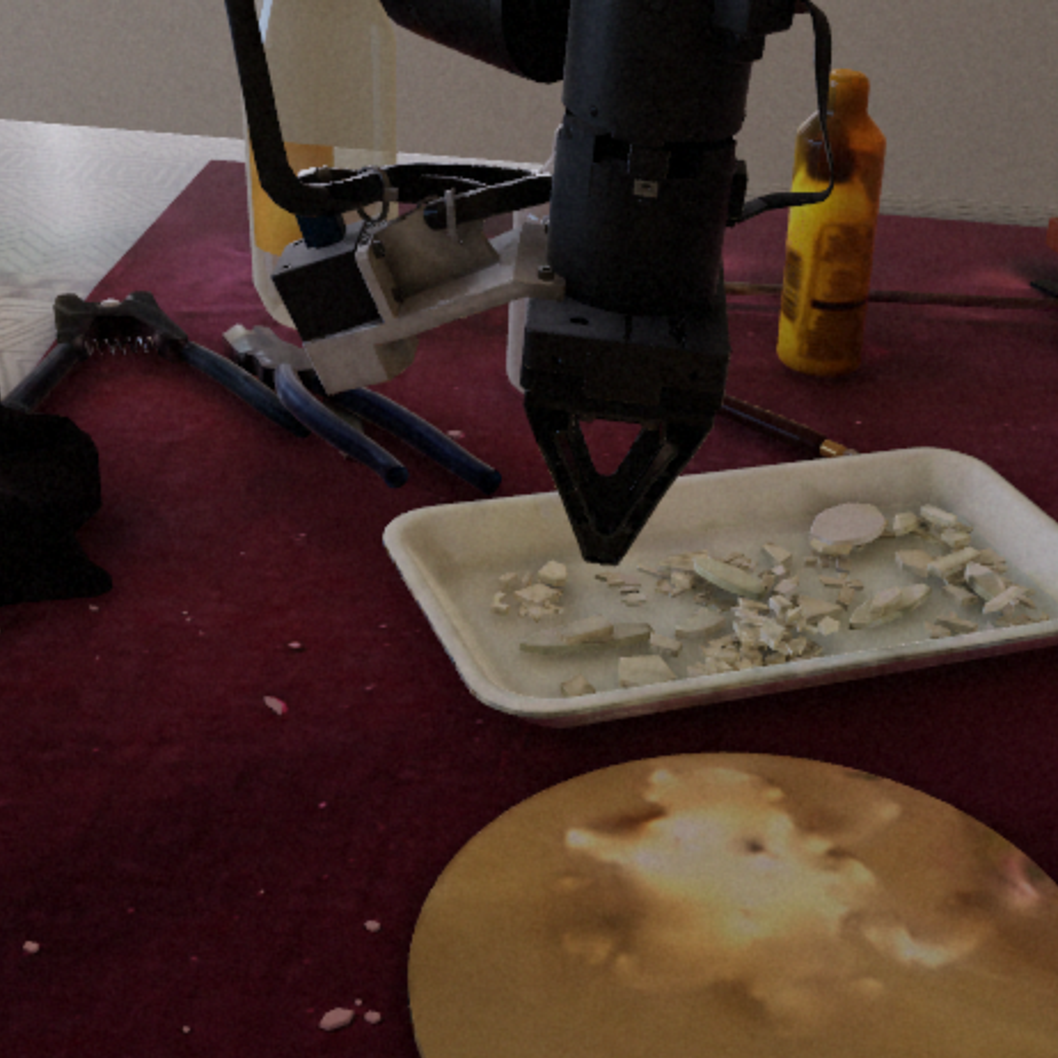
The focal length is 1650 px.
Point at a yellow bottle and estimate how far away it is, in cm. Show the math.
Location: (834, 269)
Edge pixels: (814, 375), (845, 117)
Apparent size = √((845 - 814)² + (375 - 117)²) = 260 px
True size ≈ 13.0 cm
Depth = focal length · true size / apparent size = 1650 · 13.0 / 260 = 82.5 cm
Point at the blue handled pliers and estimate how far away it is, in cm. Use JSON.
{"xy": [397, 420], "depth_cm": 74.5}
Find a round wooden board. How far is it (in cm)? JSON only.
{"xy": [770, 1033], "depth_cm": 45.9}
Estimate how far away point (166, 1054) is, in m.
0.439
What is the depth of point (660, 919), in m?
0.494
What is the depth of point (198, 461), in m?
0.723
